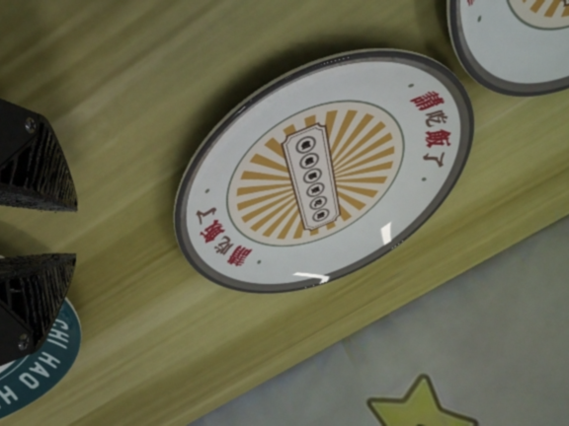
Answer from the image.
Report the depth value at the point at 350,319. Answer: 17.6 inches.
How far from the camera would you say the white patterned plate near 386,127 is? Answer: 10.9 inches.
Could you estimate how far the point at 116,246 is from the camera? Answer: 10.8 inches.
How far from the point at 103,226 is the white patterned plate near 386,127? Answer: 6.5 inches.
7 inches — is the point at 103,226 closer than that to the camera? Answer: Nope.
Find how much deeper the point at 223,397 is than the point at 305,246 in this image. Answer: 5.8 inches.
